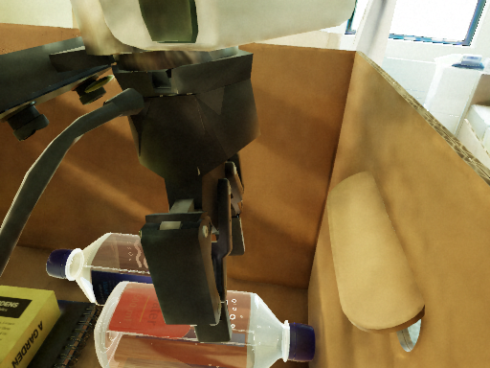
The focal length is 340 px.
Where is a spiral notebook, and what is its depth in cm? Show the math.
Location: (62, 338)
Opposite edges: (50, 330), (84, 346)
Size in pixels = √((84 - 50)² + (346 - 330)²) = 38 px
Physical size ≈ 3.5 cm
Depth = focal length · physical size / size in pixels = 340 · 3.5 / 38 = 31.3 cm
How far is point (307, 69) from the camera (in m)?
0.272
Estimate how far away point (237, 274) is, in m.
0.396
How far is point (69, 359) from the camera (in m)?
0.302
